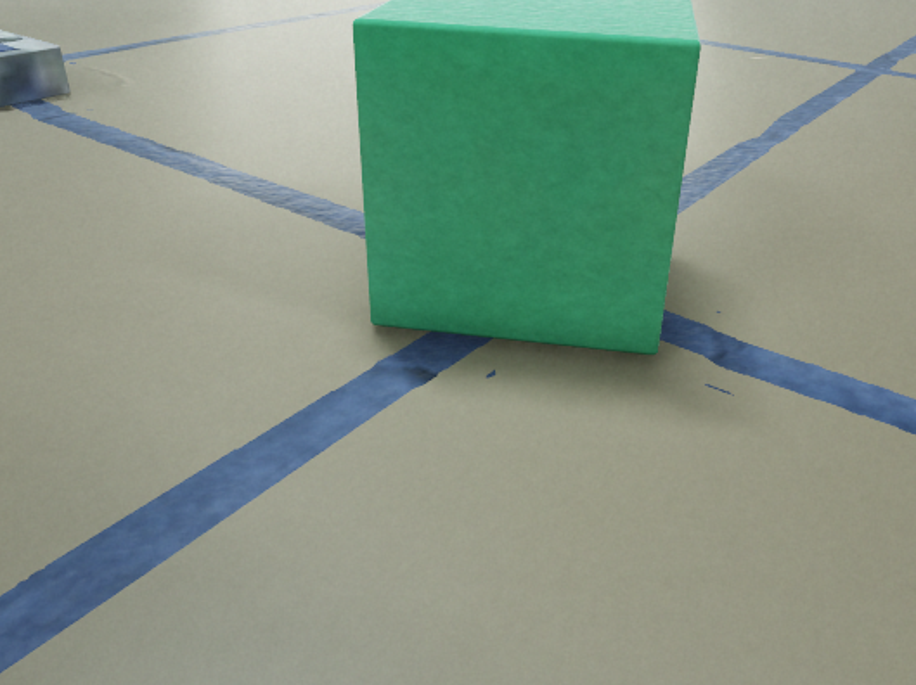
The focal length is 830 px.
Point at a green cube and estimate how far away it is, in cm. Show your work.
Pixel: (471, 121)
Edge pixels: (360, 154), (683, 173)
Apparent size = √((683 − 360)² + (173 − 154)²) = 324 px
Physical size ≈ 4.9 cm
Distance from the camera = focal length × physical size ÷ apparent size = 830 × 4.9 ÷ 324 = 12.6 cm
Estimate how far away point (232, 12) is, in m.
0.393
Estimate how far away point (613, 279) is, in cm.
13.0
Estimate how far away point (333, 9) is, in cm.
41.0
